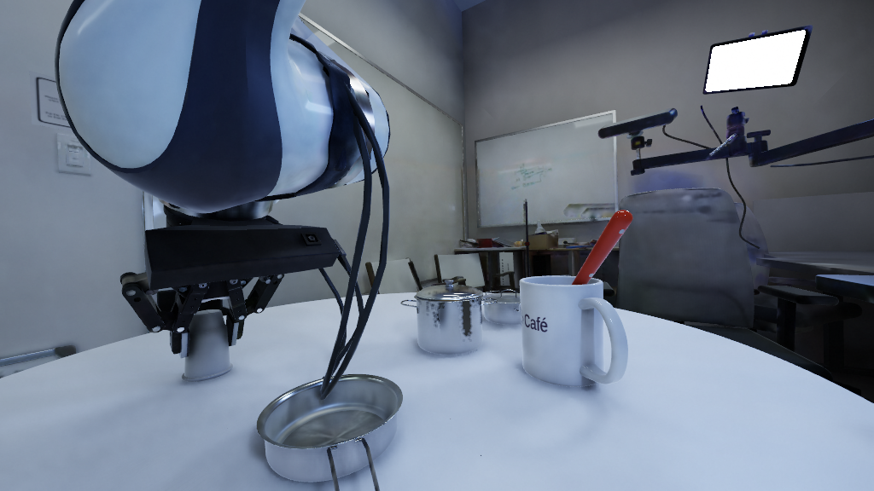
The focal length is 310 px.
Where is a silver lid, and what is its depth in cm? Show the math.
Location: (454, 293)
Edges: (420, 289), (479, 289)
Span in pixels = 479 − 420 = 59 px
Real span ≈ 8.1 cm
Depth = focal length × real span ÷ span in pixels = 310 × 8.1 ÷ 59 = 42.6 cm
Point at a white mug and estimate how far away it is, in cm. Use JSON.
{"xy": [562, 348], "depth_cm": 29.1}
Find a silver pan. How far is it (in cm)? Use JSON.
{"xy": [360, 401], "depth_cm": 26.7}
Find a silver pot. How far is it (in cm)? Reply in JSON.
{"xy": [450, 321], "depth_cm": 37.9}
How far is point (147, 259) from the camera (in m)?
0.198
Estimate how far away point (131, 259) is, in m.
1.035
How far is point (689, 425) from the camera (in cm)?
22.6
